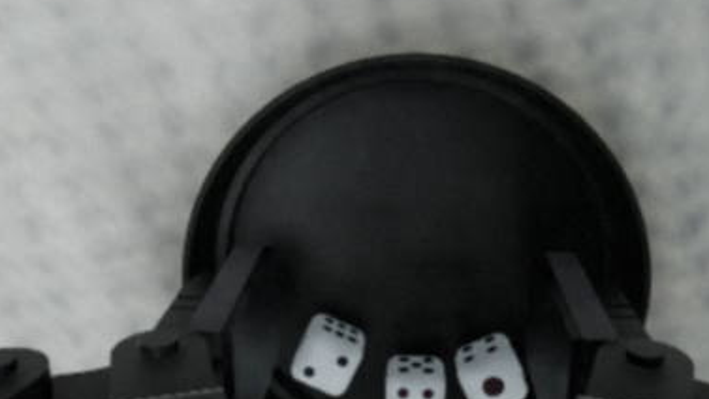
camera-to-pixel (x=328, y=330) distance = 162 mm
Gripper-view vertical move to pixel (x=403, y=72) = up
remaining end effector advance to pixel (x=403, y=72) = 15 mm
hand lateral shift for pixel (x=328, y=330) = left 14 mm
